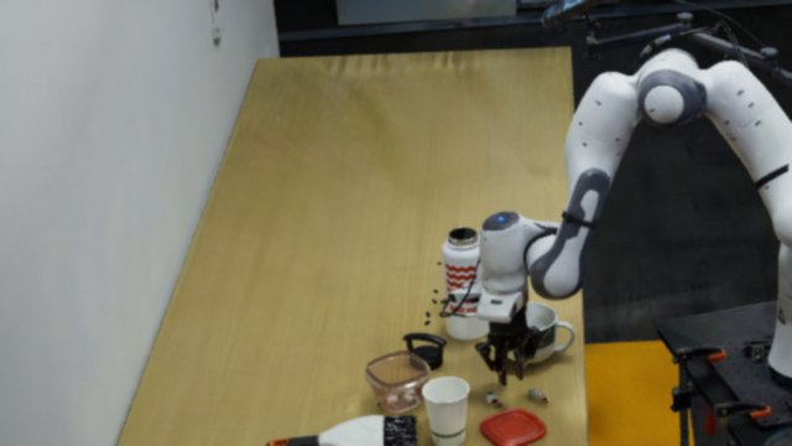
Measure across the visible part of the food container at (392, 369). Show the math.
Actual size ≈ 12.4 cm
Edge pixels: (373, 393), (429, 366)
Apparent size = √((429 − 373)² + (393 − 366)²) = 62 px
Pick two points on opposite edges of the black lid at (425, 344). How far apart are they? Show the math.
Actual size ≈ 7.9 cm
Edge pixels: (413, 333), (442, 359)
Apparent size = √((442 − 413)² + (359 − 333)²) = 39 px
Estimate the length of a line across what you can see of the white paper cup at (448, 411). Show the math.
Actual size ≈ 7.3 cm
Edge pixels: (427, 411), (466, 411)
Apparent size = 466 − 427 = 39 px
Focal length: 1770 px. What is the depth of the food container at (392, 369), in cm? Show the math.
Depth = focal length × actual size / apparent size = 1770 × 12.4 / 62 = 354.0 cm
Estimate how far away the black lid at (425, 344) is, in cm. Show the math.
Depth = focal length × actual size / apparent size = 1770 × 7.9 / 39 = 358.5 cm
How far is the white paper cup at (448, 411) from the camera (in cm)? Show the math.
Depth = focal length × actual size / apparent size = 1770 × 7.3 / 39 = 331.3 cm
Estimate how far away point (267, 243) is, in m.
4.133
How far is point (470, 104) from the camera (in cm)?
477.0
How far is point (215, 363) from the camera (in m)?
3.670
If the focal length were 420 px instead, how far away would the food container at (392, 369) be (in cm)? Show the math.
Depth = focal length × actual size / apparent size = 420 × 12.4 / 62 = 84.0 cm
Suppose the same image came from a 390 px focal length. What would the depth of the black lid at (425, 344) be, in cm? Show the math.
Depth = focal length × actual size / apparent size = 390 × 7.9 / 39 = 79.0 cm
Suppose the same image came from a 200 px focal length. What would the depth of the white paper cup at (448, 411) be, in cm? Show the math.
Depth = focal length × actual size / apparent size = 200 × 7.3 / 39 = 37.4 cm
